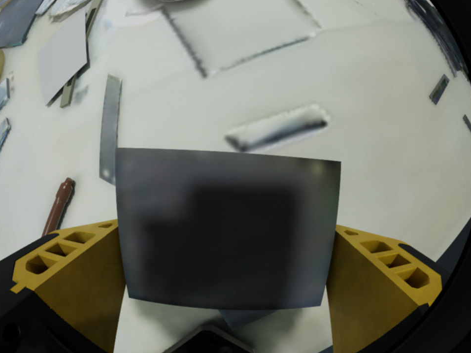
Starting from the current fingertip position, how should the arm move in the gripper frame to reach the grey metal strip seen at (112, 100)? 10.0 centimeters left, 4.3 centimeters up, 10.0 centimeters forward
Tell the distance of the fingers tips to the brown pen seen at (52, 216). 16.4 centimeters
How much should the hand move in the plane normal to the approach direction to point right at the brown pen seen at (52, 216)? 15.5 centimeters left, 3.7 centimeters down
